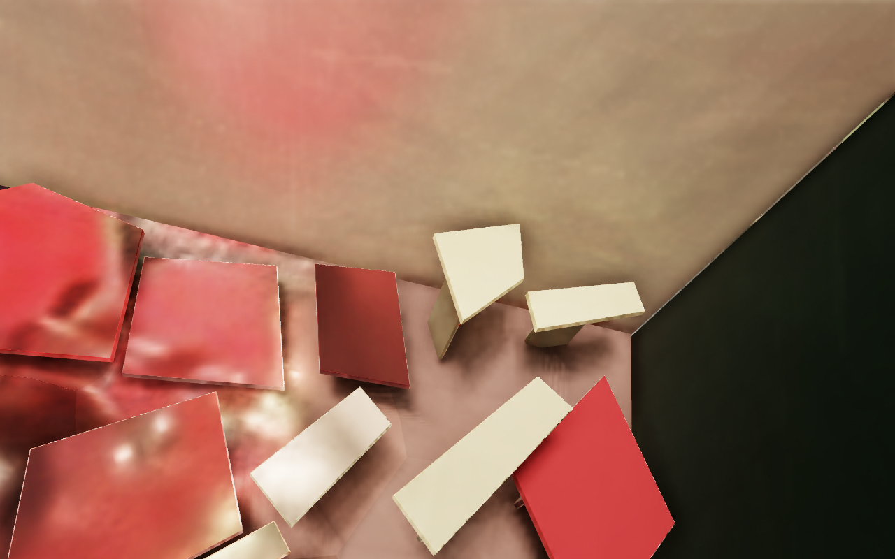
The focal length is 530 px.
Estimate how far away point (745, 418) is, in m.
0.121
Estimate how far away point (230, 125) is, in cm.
13.5
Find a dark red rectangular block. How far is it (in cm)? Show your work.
Location: (371, 313)
Edges: (317, 328), (401, 324)
Size in pixels = √((401 - 317)² + (328 - 324)²) = 84 px
Actual size ≈ 2.2 cm
Depth = focal length × actual size / size in pixels = 530 × 2.2 / 84 = 13.9 cm
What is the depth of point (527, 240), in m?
0.157
